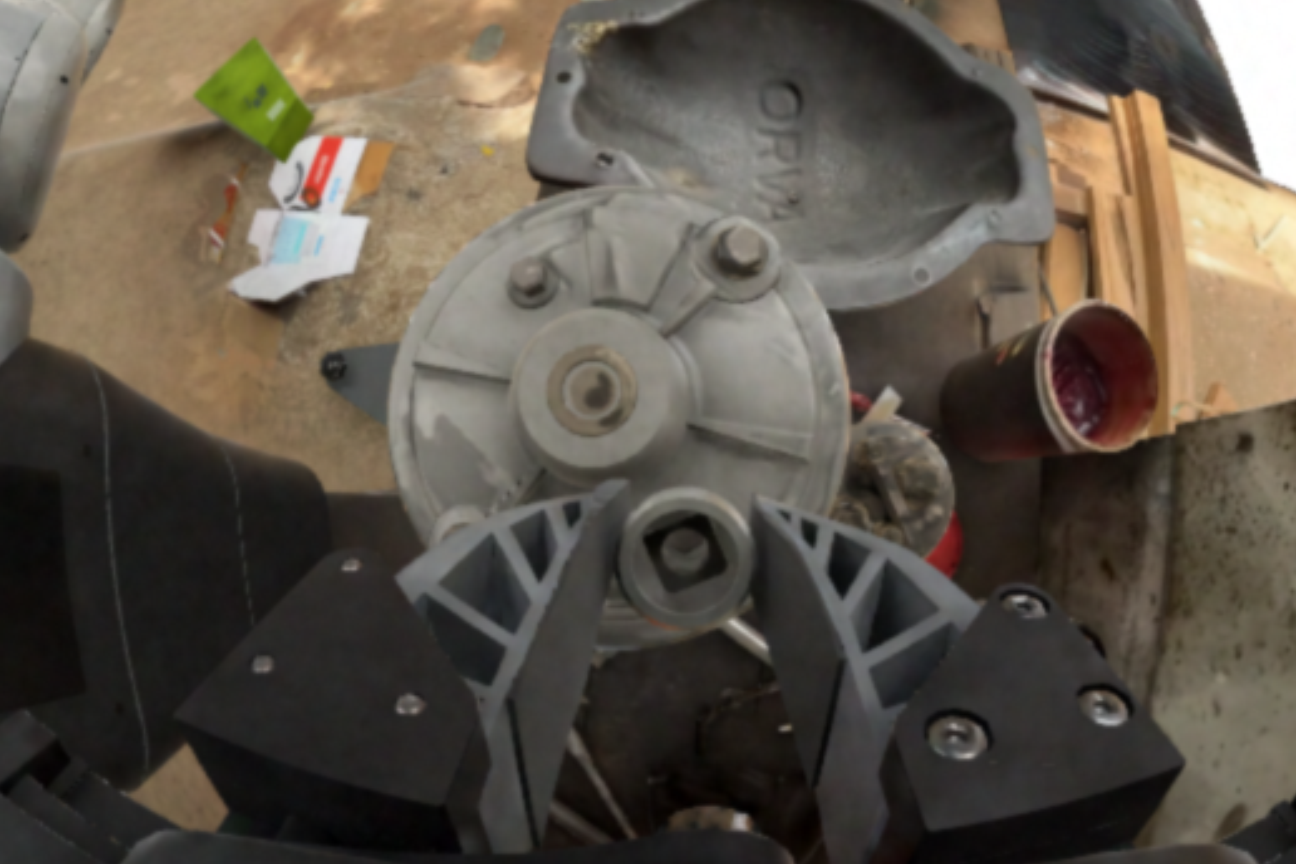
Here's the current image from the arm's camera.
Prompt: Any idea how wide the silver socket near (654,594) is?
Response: Roughly 2.3 cm.

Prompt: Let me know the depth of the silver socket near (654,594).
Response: Roughly 9.8 cm.

